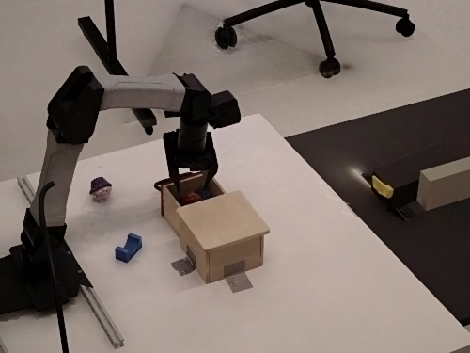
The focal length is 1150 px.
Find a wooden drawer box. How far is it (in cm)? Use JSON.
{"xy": [214, 229], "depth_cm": 237.3}
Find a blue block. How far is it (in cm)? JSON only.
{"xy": [128, 250], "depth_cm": 242.2}
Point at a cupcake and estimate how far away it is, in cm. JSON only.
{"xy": [101, 186], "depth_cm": 257.1}
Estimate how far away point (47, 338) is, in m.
2.25
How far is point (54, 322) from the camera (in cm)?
228.6
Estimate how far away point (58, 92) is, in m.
2.19
